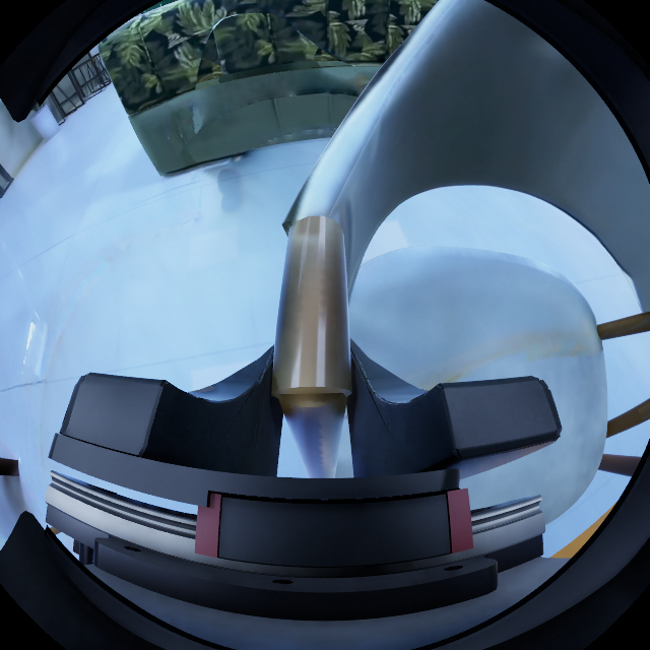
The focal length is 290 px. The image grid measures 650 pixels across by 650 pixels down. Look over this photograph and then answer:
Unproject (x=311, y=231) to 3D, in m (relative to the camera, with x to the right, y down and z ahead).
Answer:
(-0.006, -0.042, 0.122)

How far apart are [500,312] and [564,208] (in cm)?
18.9

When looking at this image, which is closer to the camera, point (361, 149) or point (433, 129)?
point (361, 149)

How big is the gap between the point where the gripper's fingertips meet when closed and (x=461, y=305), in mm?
266

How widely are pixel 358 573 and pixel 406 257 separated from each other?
38.3 cm

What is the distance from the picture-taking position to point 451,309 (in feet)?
1.101

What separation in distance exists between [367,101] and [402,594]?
8.73 inches

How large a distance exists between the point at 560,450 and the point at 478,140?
0.392 m

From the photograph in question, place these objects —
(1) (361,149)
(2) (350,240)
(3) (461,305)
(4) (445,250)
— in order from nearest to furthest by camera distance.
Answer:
(1) (361,149) → (2) (350,240) → (3) (461,305) → (4) (445,250)

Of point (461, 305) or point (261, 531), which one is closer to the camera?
point (261, 531)

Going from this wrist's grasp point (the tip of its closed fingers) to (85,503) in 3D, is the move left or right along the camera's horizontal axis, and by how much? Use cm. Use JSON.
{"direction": "left", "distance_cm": 3.2}

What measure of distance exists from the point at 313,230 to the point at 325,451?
116 millimetres

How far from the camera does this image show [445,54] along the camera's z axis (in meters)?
0.149

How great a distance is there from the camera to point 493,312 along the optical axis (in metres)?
0.332

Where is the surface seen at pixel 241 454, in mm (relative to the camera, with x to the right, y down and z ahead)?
(-22, 34, 67)

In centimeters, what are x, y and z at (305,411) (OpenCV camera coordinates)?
(-0.7, 3.2, 10.1)

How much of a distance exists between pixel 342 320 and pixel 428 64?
230 millimetres

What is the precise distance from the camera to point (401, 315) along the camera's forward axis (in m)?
0.337

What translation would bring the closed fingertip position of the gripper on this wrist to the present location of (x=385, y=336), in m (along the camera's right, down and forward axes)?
(0.076, 0.009, 0.185)

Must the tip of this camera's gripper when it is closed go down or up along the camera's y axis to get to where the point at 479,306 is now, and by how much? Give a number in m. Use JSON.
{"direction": "up", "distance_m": 0.029}

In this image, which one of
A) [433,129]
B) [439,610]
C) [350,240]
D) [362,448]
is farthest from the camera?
[433,129]

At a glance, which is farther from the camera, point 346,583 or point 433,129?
point 433,129

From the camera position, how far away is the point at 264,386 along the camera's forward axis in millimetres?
94

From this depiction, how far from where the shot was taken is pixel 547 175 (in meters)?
0.255

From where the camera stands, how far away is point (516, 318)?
32.5 centimetres

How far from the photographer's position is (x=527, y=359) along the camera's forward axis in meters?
0.305

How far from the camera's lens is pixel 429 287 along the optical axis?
0.349 m
